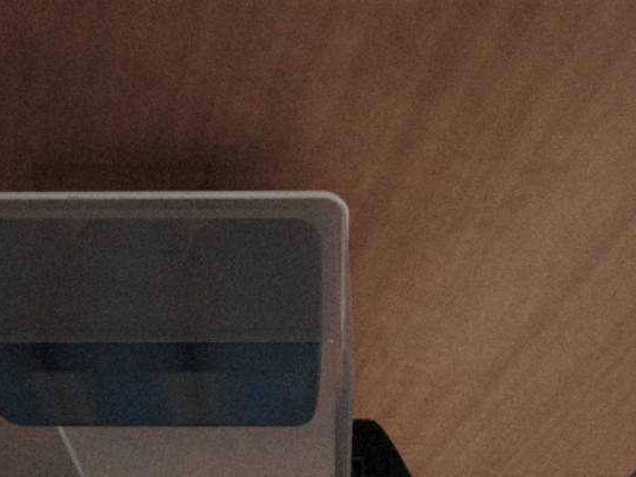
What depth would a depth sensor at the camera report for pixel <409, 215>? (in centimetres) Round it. Pixel <409, 215> sits about 12 centimeters away.
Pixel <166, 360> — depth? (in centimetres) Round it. Estimated at 9 centimeters.
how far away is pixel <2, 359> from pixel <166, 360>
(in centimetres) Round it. It comes to 2 centimeters.
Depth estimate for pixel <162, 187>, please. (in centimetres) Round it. About 12 centimeters.
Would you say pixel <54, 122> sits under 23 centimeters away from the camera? Yep
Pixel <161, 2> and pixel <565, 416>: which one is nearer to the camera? Closer: pixel <161, 2>
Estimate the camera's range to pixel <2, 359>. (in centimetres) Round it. 9 centimeters.
